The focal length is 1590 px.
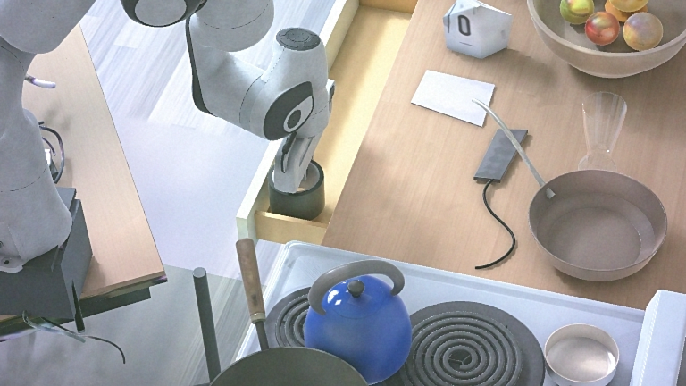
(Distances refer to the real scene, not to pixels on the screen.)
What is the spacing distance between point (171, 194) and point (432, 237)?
1.445 m

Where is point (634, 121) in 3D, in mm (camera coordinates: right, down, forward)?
(484, -118, 2635)

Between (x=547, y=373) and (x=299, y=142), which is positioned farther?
(x=299, y=142)

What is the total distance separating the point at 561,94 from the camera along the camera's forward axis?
8.817ft

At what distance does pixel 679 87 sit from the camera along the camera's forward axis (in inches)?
105.88

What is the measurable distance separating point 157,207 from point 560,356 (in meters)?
1.704

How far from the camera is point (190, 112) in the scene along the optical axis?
4.003 meters

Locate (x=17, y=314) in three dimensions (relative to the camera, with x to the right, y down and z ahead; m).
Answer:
(-0.525, 0.197, 2.562)

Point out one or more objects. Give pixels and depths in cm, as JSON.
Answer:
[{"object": "white paper", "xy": [433, 95], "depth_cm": 269.2}, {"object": "small pan", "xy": [587, 365], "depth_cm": 224.9}, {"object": "brown frying pan", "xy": [609, 239], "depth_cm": 245.1}, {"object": "red apple", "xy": [603, 23], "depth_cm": 264.0}, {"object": "clear drinking glass", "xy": [606, 105], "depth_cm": 249.7}, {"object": "blue kettle", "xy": [392, 331], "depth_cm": 218.3}]

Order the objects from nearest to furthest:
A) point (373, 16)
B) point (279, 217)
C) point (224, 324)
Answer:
1. point (279, 217)
2. point (373, 16)
3. point (224, 324)

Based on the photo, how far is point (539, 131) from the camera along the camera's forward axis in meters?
2.627

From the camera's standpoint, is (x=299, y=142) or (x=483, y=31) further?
(x=483, y=31)

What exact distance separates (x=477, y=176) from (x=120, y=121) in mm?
1642

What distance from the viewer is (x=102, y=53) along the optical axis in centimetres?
417.0

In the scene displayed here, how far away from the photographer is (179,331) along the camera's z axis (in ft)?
11.544

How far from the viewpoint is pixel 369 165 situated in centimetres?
258.7

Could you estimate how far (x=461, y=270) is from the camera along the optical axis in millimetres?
2426
